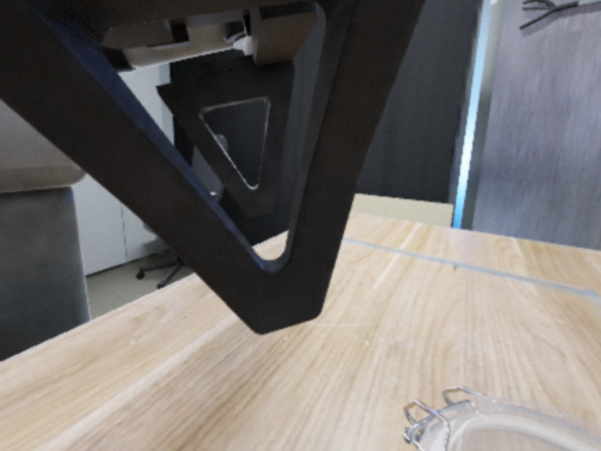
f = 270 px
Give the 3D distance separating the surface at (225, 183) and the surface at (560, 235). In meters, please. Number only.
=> 1.92
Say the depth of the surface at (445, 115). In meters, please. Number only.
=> 1.51
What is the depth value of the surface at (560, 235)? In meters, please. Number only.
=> 1.46
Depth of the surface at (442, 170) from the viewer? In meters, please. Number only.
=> 1.60
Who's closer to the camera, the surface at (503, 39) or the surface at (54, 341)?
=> surface at (54, 341)
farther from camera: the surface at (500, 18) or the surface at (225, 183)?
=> surface at (500, 18)
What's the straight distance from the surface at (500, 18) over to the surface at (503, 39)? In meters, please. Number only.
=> 0.10
